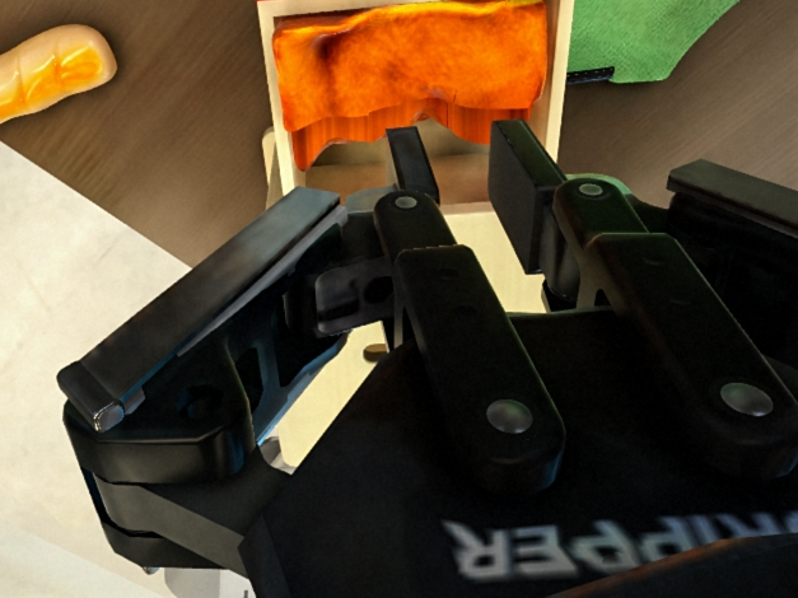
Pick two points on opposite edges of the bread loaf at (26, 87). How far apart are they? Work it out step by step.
True span: about 3.2 cm
Edge pixels: (10, 50), (36, 111)
Span in the image = sqrt((36 - 10)^2 + (111 - 50)^2) = 66 px
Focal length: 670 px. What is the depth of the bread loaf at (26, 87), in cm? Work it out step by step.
Depth = focal length * true span / span in the image = 670 * 3.2 / 66 = 32.5 cm
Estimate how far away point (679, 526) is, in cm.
6.7
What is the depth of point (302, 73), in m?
0.243
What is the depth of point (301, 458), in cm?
35.4
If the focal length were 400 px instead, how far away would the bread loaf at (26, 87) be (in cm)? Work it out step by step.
Depth = focal length * true span / span in the image = 400 * 3.2 / 66 = 19.4 cm
